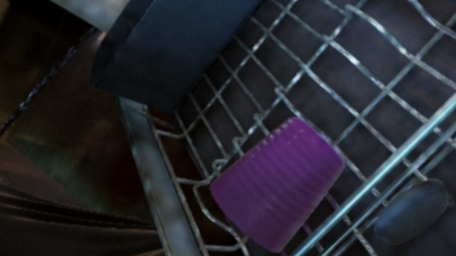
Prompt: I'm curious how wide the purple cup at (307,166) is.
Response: 3.4 in

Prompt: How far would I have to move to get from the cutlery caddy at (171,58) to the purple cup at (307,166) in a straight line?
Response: 10.0 in

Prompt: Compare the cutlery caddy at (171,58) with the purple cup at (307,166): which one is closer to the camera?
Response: The purple cup

